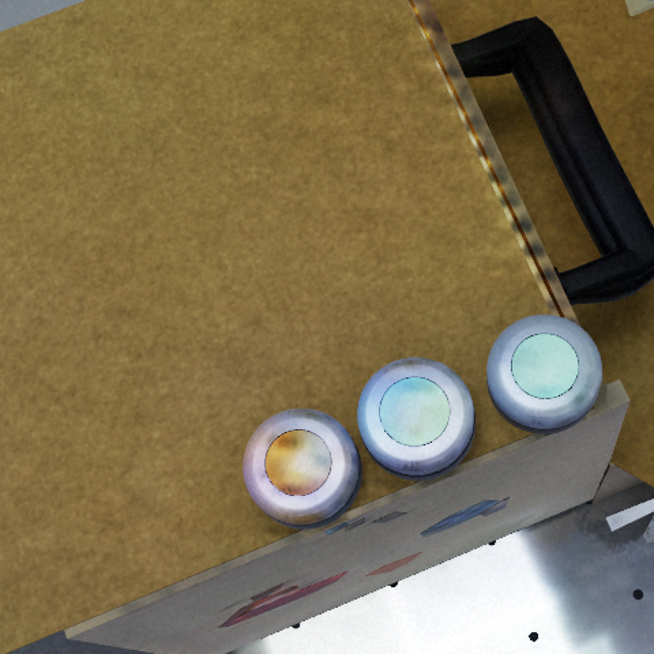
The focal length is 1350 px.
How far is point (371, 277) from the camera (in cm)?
89.3
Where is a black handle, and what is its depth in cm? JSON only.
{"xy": [604, 202], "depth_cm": 94.2}
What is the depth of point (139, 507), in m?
0.870
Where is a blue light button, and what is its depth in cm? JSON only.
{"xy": [444, 446], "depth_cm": 81.7}
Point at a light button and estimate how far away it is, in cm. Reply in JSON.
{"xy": [312, 503], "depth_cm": 81.9}
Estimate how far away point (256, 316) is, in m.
0.895
